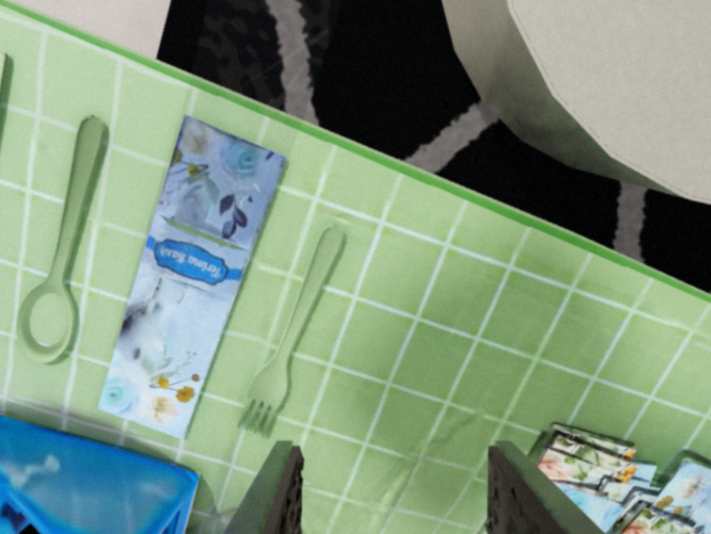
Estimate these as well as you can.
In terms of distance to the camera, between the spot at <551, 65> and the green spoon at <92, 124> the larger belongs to the spot at <551, 65>.
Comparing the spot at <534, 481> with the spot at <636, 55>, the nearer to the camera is the spot at <534, 481>.
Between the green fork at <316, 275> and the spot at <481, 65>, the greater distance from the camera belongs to the spot at <481, 65>.
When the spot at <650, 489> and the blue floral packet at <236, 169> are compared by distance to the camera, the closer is the blue floral packet at <236, 169>.
